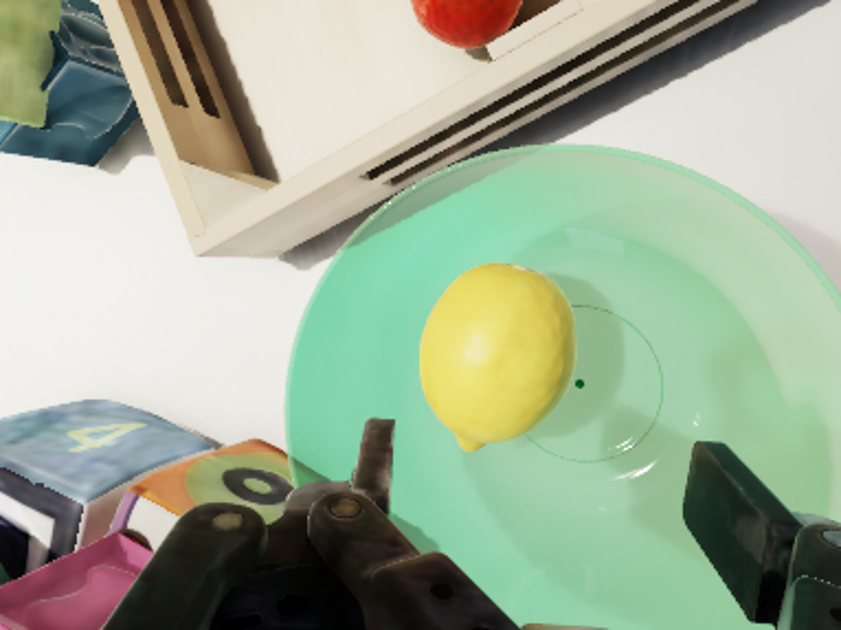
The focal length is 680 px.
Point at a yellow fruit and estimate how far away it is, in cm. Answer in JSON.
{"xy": [517, 369], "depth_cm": 20.7}
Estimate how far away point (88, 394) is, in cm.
33.8
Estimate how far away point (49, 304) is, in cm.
34.5
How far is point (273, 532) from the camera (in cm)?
11.6
